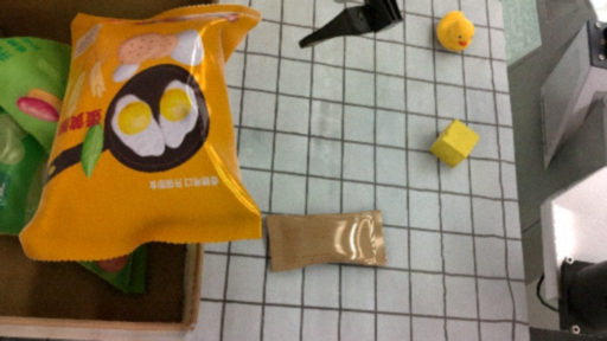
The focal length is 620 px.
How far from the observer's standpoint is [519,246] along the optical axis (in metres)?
0.715

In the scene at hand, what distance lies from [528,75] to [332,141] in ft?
1.926

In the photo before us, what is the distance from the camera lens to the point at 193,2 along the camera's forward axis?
22.85 inches

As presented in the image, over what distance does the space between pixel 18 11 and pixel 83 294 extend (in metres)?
0.277

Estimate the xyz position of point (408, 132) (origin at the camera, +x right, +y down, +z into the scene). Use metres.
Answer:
(0.124, -0.045, 0.733)

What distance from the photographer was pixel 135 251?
0.599m

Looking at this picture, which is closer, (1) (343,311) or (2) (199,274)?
(2) (199,274)

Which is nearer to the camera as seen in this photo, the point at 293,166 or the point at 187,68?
the point at 187,68

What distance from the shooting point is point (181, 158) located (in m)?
0.414

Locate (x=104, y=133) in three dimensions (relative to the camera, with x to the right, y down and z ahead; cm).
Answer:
(-13.7, -2.6, 42.9)

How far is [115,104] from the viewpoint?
436mm

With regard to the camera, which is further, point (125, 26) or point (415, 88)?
point (415, 88)

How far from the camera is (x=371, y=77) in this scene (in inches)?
29.40

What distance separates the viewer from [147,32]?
1.544ft

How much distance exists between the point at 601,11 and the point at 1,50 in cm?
84.9

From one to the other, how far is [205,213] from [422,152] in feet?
1.230

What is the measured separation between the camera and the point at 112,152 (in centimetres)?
42.1

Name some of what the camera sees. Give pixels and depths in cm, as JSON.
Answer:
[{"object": "yellow rubber duck", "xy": [457, 33], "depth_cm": 75.8}, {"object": "brown packet", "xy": [295, 248], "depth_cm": 63.7}, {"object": "yellow block", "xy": [462, 136], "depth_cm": 70.6}, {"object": "yellow snack bag", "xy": [126, 107], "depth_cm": 43.3}]
